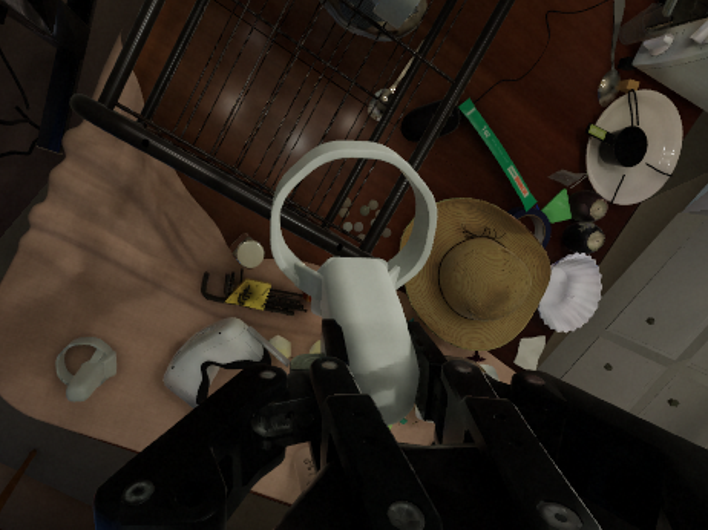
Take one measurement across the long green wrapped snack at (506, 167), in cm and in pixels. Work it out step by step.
True span ~ 23.6 cm
Edge pixels: (464, 102), (532, 206)
Apparent span = sqrt((532 - 464)**2 + (206 - 102)**2) = 124 px
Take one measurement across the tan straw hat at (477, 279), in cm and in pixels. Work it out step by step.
True span ~ 26.9 cm
Edge pixels: (453, 345), (504, 211)
Apparent span = sqrt((504 - 453)**2 + (345 - 211)**2) = 143 px
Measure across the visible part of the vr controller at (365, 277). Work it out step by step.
True span ~ 8.0 cm
Edge pixels: (312, 313), (435, 232)
Apparent span = sqrt((435 - 312)**2 + (313 - 232)**2) = 147 px
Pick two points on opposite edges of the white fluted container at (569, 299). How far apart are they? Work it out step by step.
True span ~ 17.0 cm
Edge pixels: (560, 332), (584, 253)
Apparent span = sqrt((584 - 560)**2 + (332 - 253)**2) = 83 px
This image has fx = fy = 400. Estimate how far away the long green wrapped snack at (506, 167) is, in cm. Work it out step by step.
Distance = focal length * true span / apparent span = 400 * 23.6 / 124 = 76.1 cm
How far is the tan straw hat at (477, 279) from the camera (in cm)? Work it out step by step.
Distance = focal length * true span / apparent span = 400 * 26.9 / 143 = 75.2 cm
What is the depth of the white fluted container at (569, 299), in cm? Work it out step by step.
Distance = focal length * true span / apparent span = 400 * 17.0 / 83 = 81.9 cm
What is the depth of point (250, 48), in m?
0.660
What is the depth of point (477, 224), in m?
0.751
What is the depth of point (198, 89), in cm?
66.0
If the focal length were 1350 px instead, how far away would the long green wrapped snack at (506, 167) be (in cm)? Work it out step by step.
Distance = focal length * true span / apparent span = 1350 * 23.6 / 124 = 256.9 cm
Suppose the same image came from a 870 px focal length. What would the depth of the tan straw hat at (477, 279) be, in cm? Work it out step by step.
Distance = focal length * true span / apparent span = 870 * 26.9 / 143 = 163.7 cm
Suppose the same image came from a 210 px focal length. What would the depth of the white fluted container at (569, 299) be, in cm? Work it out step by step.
Distance = focal length * true span / apparent span = 210 * 17.0 / 83 = 43.0 cm
